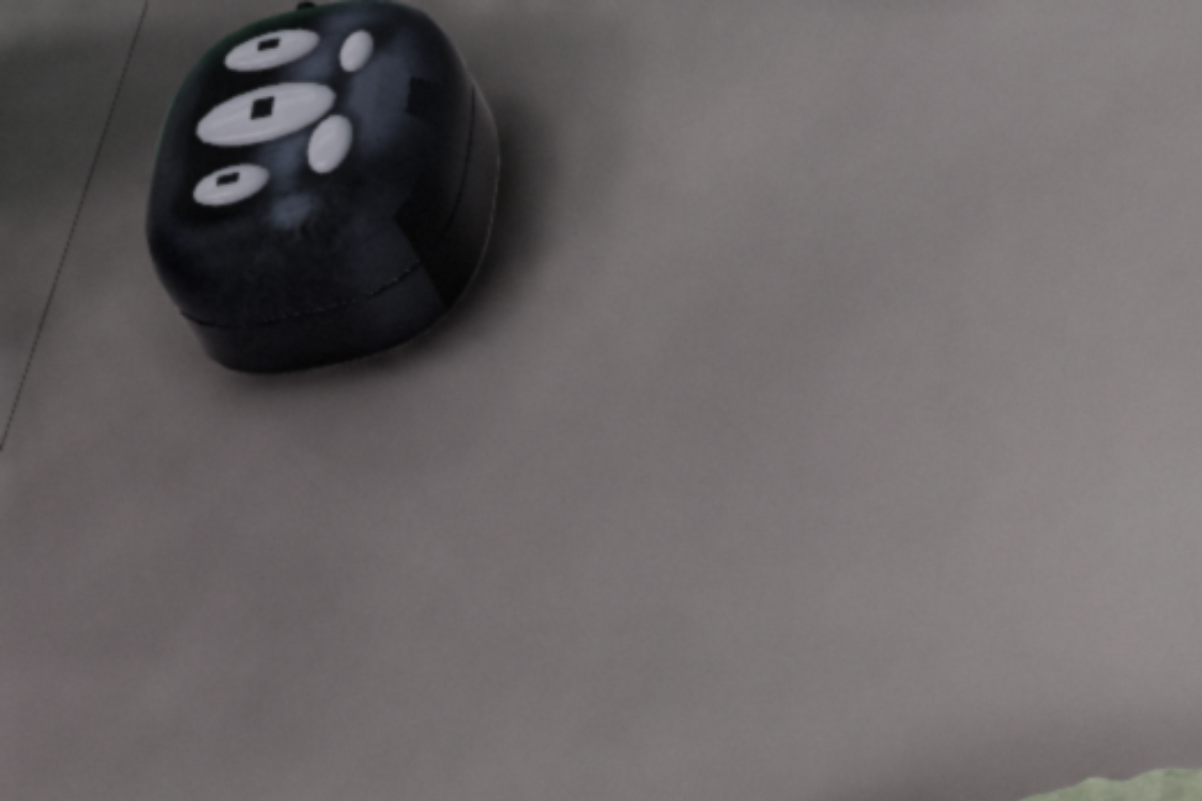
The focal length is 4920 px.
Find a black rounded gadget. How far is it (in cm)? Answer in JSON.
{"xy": [325, 196], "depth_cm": 80.3}
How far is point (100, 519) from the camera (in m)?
0.814
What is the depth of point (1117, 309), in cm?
77.7
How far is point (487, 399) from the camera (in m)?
0.806
